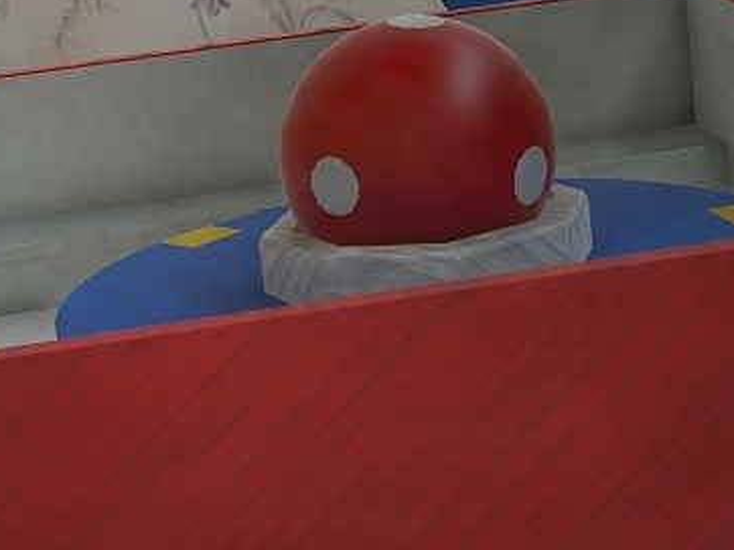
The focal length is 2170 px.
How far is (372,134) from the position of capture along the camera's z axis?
1.551 ft

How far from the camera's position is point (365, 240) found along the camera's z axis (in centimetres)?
48.1

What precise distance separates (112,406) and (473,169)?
14.4cm

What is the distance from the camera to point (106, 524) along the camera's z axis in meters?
0.358

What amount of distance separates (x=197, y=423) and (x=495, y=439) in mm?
50

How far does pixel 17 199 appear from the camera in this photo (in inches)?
25.16

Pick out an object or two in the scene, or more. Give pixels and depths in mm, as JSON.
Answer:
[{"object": "ball", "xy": [418, 149], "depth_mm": 471}]

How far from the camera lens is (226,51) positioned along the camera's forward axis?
0.639m

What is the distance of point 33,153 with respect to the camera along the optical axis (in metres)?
0.636

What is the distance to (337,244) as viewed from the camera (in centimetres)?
48.8

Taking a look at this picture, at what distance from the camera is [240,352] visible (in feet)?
1.163

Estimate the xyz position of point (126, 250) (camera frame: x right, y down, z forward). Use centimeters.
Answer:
(-6.8, -0.7, 61.8)

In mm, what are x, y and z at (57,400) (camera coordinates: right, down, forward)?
(-50, 20, 351)

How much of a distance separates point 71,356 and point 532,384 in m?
0.076
